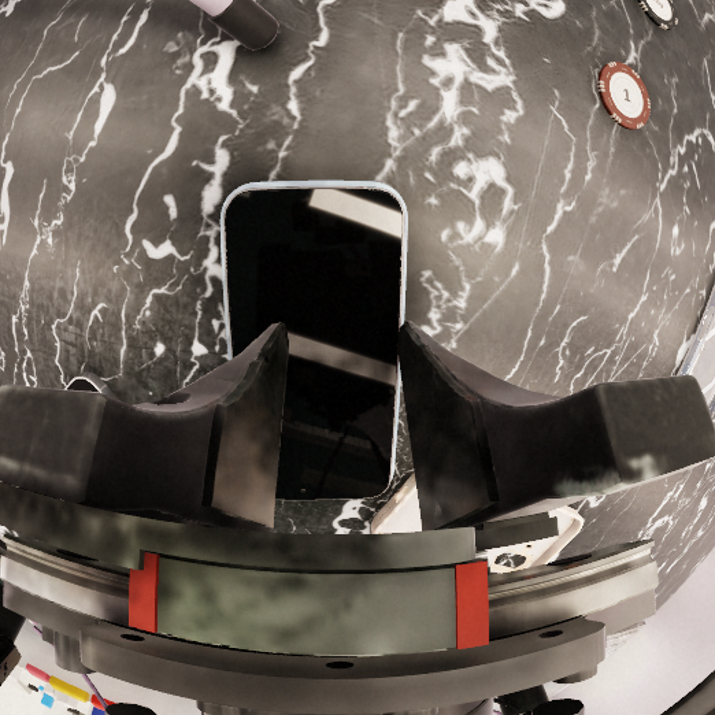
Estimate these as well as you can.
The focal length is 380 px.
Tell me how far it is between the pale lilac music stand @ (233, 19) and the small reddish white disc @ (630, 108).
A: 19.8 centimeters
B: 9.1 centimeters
A: 19.8 centimeters
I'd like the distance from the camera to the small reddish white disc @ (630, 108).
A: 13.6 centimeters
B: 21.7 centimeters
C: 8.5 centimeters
A: 13.6 centimeters
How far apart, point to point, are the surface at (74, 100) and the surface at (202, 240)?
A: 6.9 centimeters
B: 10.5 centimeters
B: 10.5 centimeters
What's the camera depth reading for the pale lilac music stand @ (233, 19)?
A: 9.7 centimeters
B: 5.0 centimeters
A: 9.7 centimeters
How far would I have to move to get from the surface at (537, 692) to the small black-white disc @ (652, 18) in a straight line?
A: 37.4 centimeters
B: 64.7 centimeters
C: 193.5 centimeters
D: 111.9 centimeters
B: 64.7 centimeters
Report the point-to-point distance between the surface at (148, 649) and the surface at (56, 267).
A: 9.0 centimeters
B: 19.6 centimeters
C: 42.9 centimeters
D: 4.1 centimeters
B: 19.6 centimeters
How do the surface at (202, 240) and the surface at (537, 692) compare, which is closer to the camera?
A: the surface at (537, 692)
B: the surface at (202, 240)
B: the surface at (202, 240)
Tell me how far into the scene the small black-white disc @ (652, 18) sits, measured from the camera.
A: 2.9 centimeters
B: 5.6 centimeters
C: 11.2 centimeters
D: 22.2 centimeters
C: 11.2 centimeters
